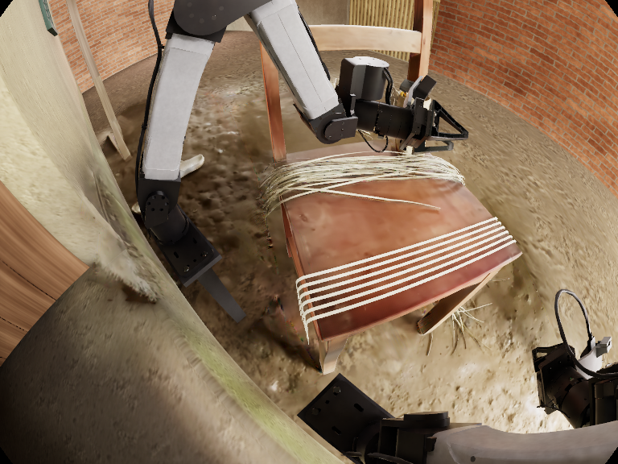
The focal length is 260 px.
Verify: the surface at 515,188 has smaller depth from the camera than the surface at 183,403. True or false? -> false
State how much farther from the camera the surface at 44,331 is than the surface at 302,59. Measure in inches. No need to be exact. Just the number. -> 6
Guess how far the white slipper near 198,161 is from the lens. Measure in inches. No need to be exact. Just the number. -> 49
